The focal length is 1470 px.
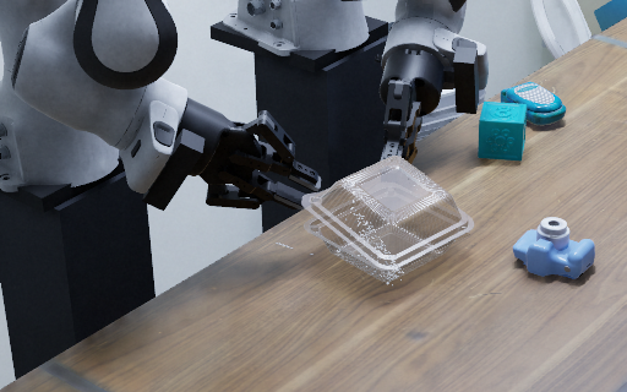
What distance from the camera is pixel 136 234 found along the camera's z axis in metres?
1.869

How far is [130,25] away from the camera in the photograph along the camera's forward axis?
4.560ft

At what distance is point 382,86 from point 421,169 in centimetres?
11.7

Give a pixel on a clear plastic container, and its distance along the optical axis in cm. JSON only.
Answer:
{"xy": [399, 199], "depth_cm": 158.3}

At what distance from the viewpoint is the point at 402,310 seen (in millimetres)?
1542

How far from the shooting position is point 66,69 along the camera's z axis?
58.49 inches

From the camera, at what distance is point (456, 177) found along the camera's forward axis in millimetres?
1793

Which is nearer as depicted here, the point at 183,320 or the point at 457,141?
the point at 183,320

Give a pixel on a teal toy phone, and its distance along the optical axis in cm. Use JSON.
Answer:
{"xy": [540, 102], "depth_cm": 189.8}

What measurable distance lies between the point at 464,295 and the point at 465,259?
7.4cm

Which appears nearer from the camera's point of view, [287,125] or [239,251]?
[239,251]

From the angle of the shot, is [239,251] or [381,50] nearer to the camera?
[239,251]

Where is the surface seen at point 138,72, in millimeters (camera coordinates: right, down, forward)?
(-168, -118, 1409)

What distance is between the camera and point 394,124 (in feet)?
5.587

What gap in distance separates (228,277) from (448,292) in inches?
9.50

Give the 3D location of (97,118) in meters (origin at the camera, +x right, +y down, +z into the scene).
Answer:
(-0.222, -0.080, 1.508)

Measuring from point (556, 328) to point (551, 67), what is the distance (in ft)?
2.124

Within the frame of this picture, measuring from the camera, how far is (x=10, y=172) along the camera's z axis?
1.785 metres

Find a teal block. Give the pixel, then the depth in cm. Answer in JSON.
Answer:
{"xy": [508, 119], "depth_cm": 180.9}

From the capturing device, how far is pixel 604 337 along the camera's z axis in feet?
4.889
